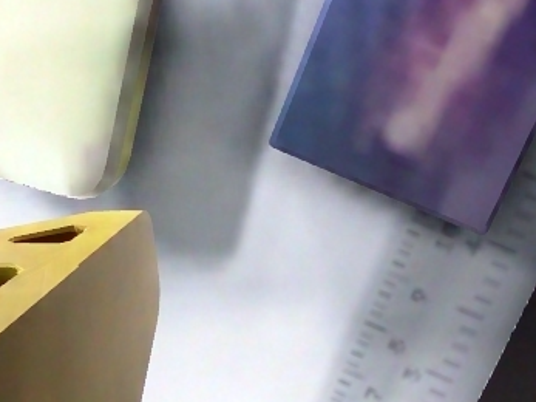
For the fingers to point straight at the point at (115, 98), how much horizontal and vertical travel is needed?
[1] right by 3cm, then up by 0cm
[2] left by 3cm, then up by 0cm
[2]
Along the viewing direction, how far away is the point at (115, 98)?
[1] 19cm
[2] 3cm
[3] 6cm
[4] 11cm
[4]
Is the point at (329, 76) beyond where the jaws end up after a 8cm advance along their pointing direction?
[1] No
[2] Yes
[1]
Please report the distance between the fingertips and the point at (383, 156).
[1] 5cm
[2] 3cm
[2]
